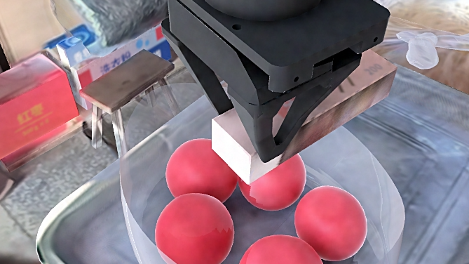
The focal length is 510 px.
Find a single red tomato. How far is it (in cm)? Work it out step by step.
Location: (207, 224)
Opposite edges: (165, 207), (227, 254)
Apparent span = sqrt((227 - 165)^2 + (254 - 207)^2) = 78 px
True span: about 5.7 cm
Distance = focal length * true span / apparent span = 510 * 5.7 / 78 = 37.3 cm
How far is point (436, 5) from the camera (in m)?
0.740
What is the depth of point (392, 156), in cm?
47.5
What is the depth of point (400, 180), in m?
0.455
